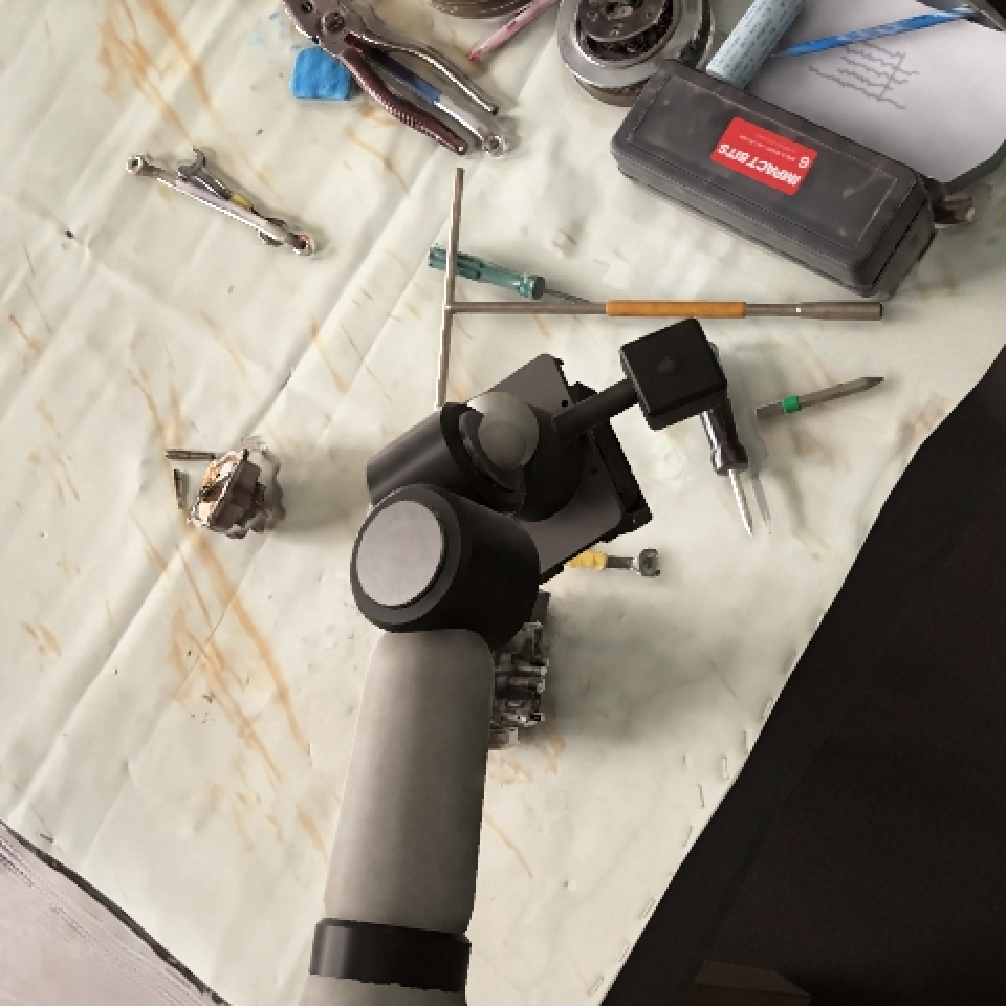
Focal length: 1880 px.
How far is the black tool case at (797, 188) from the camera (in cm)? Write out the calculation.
Real size ≈ 20.6 cm
Edges: (633, 106), (907, 243)
Apparent size = √((907 − 633)² + (243 − 106)²) = 306 px
Distance from the camera = focal length × real size ÷ apparent size = 1880 × 20.6 ÷ 306 = 126.6 cm
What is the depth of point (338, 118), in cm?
138.1
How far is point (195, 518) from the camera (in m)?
1.292
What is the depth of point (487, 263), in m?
1.288
